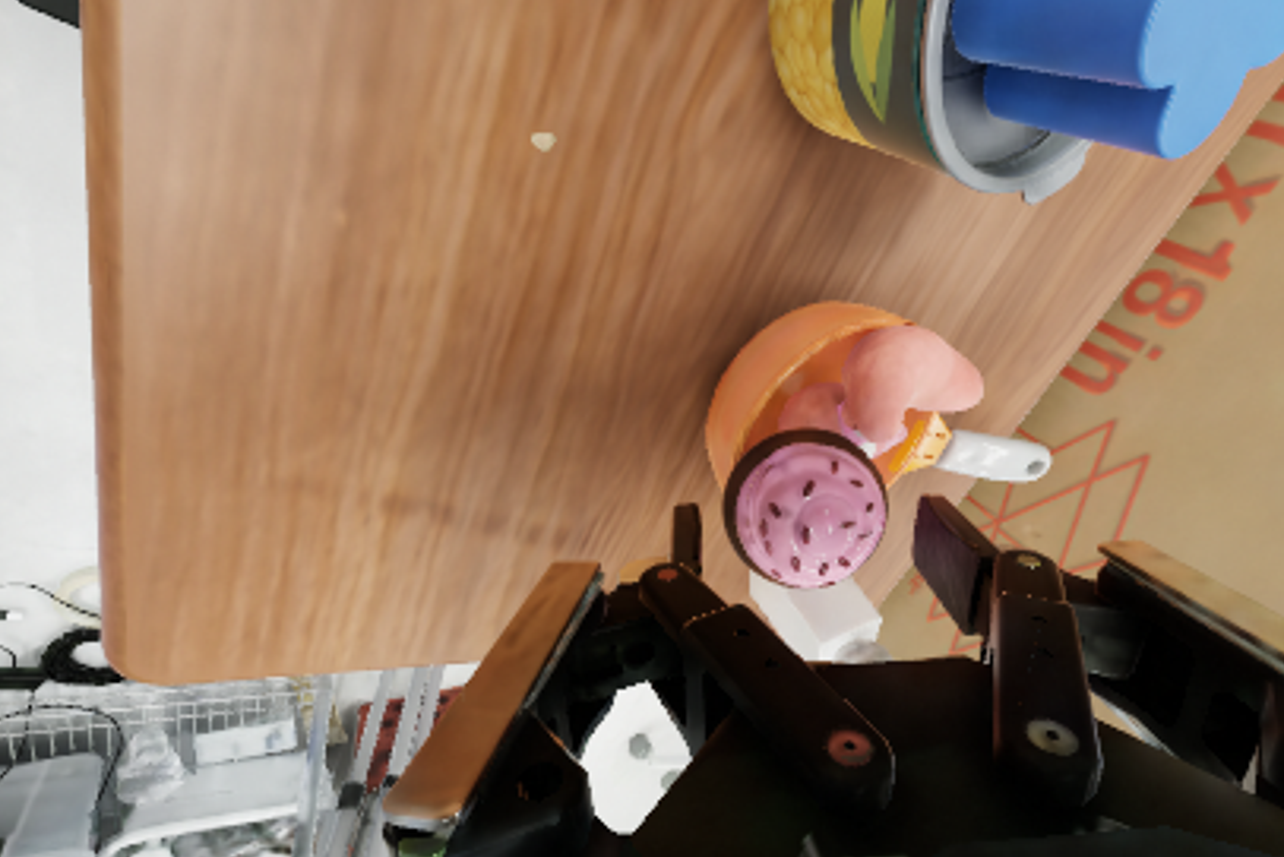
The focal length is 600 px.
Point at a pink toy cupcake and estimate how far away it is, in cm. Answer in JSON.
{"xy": [801, 539], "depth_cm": 16.4}
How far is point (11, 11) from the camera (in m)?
0.549
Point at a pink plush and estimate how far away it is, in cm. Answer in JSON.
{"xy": [899, 365], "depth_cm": 17.2}
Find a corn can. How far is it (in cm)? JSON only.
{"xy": [864, 45], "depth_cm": 12.0}
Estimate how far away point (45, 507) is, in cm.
80.2
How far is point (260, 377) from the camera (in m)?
0.145
